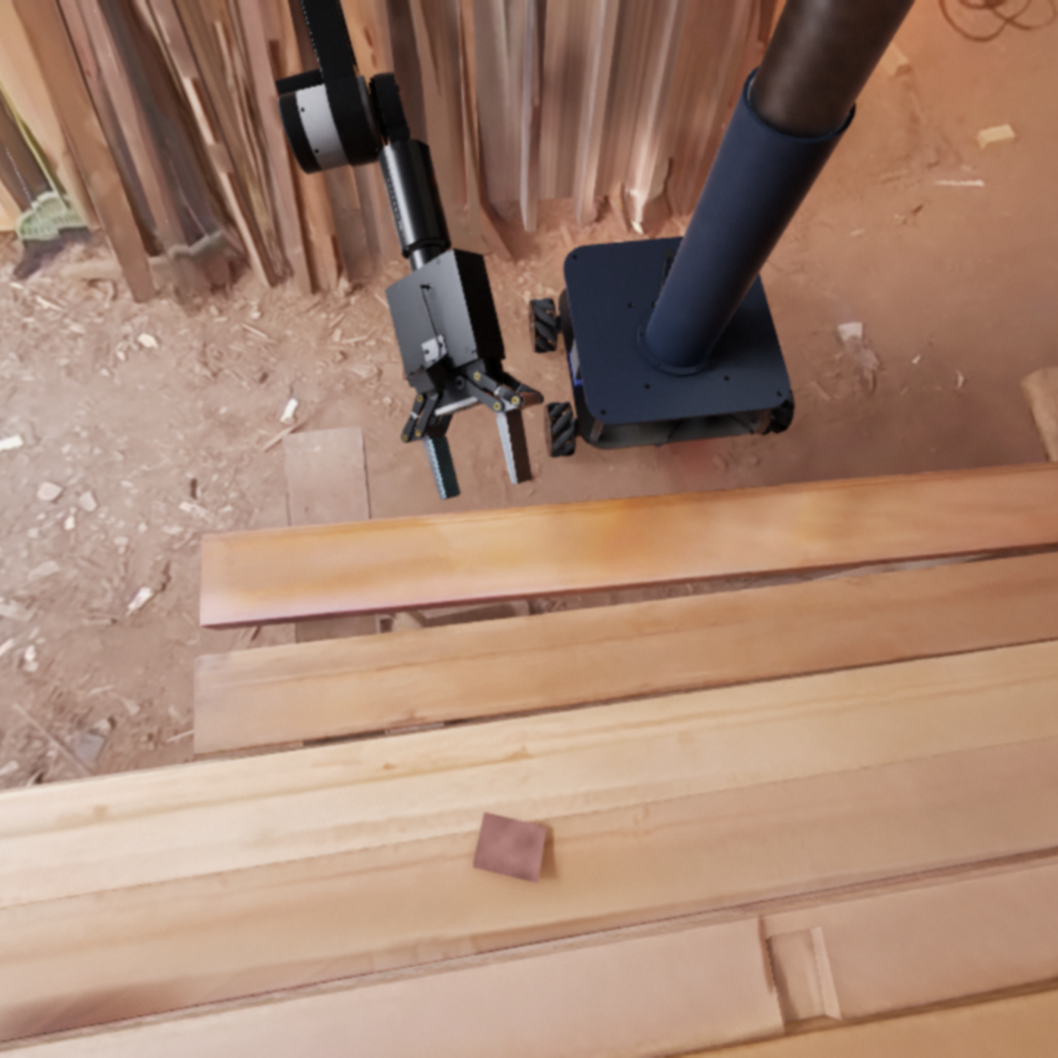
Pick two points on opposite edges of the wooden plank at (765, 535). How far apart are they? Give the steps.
Physical size ≈ 10.6 cm
Endpoints: (762, 486), (769, 575)
Size in the image = sqrt((769 - 762)^2 + (575 - 486)^2) = 89 px
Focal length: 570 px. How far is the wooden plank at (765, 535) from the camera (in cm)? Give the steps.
Distance from the camera = focal length * physical size / size in the image = 570 * 10.6 / 89 = 67.9 cm
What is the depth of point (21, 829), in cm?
54.1
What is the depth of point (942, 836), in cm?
59.0
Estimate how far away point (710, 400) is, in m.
1.301
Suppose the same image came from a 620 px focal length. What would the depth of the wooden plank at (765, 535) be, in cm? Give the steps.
Distance from the camera = focal length * physical size / size in the image = 620 * 10.6 / 89 = 73.8 cm
